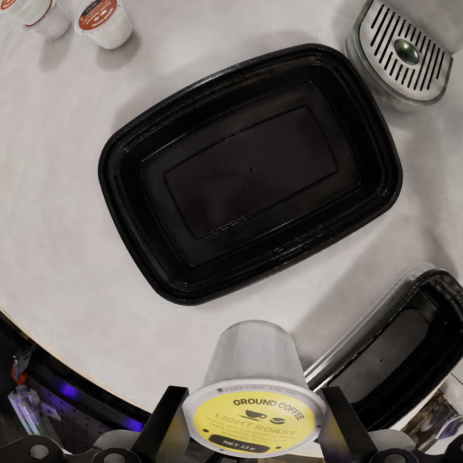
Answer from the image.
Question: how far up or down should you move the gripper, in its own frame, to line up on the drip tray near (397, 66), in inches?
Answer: 8.4 up

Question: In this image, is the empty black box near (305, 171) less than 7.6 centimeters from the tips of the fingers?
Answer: no

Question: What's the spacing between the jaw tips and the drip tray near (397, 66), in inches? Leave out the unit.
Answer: 10.1

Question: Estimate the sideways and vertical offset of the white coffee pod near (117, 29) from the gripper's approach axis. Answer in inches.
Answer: 4.9 left, then 10.0 up

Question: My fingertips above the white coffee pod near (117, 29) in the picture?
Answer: no

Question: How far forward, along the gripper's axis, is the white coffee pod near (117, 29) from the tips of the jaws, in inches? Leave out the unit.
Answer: 2.5

